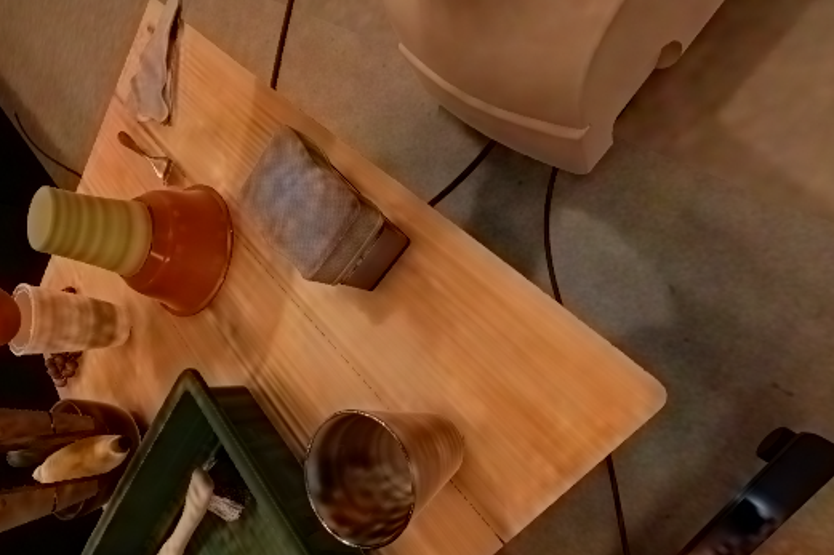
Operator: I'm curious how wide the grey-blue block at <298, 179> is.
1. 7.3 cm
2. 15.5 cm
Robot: 1
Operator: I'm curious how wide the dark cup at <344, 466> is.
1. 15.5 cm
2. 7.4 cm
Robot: 2
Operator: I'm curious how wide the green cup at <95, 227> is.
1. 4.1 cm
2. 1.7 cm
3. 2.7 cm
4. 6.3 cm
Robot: 4
